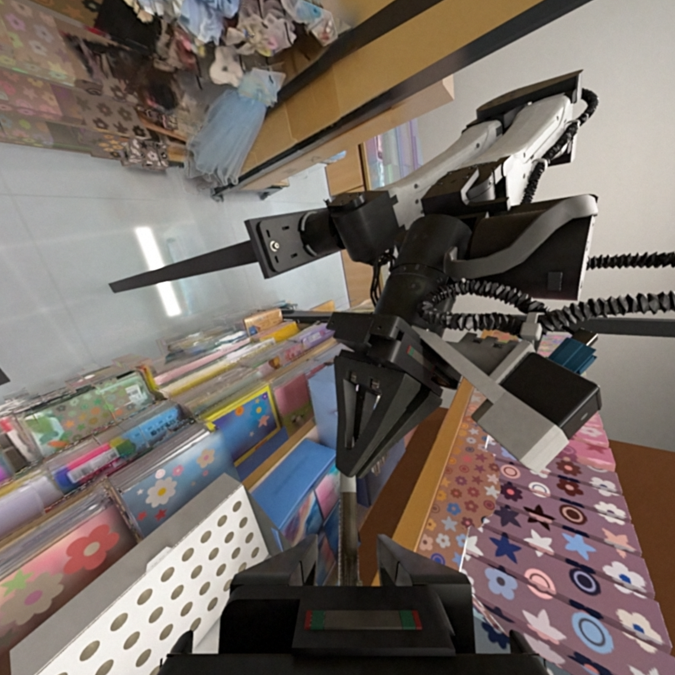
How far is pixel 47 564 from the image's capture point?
354mm

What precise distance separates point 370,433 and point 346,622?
0.318 ft

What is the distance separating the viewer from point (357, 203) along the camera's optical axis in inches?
12.17

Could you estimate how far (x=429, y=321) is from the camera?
15.5 centimetres

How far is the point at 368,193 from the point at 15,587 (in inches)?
25.58

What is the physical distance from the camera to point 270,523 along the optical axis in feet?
1.044

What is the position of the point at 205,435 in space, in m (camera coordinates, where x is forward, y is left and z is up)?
(0.490, 0.241, -0.175)

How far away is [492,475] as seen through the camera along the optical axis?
317mm

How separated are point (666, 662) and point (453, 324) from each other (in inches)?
11.33

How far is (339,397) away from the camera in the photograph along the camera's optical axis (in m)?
0.197

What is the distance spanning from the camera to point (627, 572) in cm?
22.9

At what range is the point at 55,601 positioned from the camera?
0.362 metres

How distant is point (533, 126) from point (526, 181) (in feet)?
0.246

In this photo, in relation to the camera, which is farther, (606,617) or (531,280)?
(606,617)

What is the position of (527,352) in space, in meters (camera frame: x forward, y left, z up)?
(0.127, -0.095, -0.006)

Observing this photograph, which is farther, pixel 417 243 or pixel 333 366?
pixel 333 366

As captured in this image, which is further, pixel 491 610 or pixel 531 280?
pixel 491 610

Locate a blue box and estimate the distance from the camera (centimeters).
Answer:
(273, 491), 37.0 centimeters
